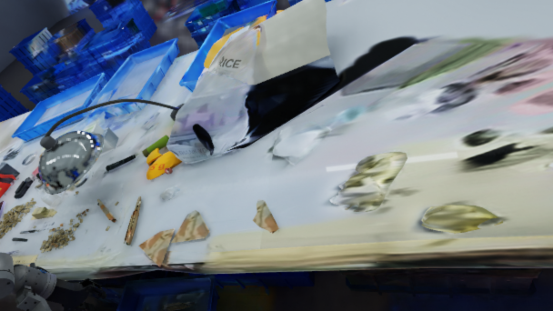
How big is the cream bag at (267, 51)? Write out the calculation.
Physical span ≈ 37.4 cm
Opposite edges: (222, 74), (326, 22)
Apparent span = √((326 − 222)² + (74 − 22)²) = 116 px
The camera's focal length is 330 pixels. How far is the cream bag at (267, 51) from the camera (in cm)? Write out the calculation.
Depth = focal length × physical span / apparent span = 330 × 37.4 / 116 = 106.4 cm
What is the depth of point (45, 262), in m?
1.060
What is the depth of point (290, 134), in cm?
93.4
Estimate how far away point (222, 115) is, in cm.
102.8
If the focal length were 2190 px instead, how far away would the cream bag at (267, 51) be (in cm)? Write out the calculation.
Depth = focal length × physical span / apparent span = 2190 × 37.4 / 116 = 706.1 cm
